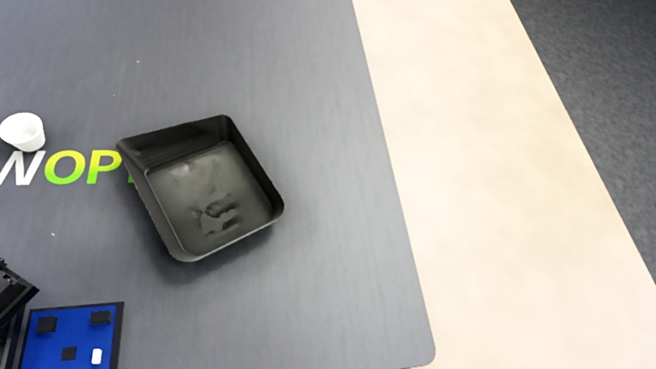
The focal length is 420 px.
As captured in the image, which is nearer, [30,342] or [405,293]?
[30,342]

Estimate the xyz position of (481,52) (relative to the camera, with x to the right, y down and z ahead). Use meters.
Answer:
(0.229, -0.197, 0.625)

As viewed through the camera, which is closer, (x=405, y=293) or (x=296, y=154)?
(x=405, y=293)

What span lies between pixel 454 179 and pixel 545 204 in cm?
11.4

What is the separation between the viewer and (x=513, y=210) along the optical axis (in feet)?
1.612

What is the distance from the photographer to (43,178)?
415 millimetres

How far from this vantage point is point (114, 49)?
512 millimetres

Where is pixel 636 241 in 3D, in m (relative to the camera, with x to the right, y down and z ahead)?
(1.056, 0.194, 1.431)

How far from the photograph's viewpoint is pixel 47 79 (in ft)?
1.554

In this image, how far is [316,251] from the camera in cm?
42.4

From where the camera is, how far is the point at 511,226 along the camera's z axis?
479 mm

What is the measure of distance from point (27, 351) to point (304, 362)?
0.731 feet

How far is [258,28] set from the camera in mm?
570

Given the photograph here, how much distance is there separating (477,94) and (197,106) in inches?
14.67

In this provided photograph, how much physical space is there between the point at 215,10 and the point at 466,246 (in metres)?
0.448

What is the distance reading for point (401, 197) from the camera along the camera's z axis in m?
0.475

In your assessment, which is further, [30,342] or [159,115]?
[159,115]

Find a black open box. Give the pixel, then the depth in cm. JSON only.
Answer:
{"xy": [213, 161], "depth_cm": 45.3}
